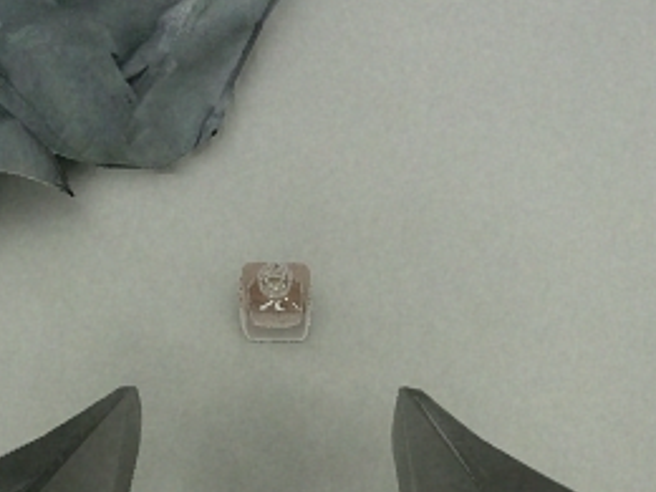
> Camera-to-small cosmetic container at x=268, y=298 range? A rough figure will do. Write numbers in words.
Twenty-one centimetres.
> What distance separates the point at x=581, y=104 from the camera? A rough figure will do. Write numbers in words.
Thirty-one centimetres.
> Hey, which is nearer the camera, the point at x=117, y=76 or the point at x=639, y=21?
The point at x=117, y=76.
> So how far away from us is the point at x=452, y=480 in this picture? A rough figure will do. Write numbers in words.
Ten centimetres.
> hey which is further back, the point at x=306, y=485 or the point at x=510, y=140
The point at x=510, y=140.
